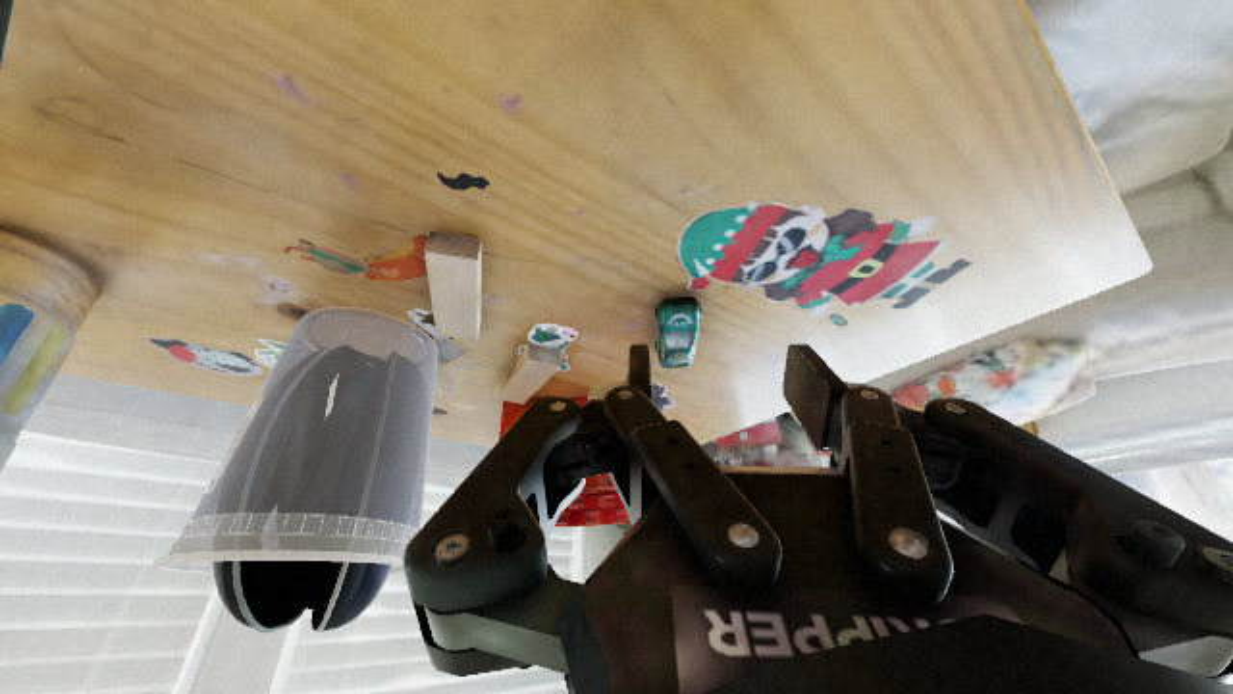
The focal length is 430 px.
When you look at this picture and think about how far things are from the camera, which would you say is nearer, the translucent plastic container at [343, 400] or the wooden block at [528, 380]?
The translucent plastic container.
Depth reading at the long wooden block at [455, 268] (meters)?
Roughly 0.22 meters.
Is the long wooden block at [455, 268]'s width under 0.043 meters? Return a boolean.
True
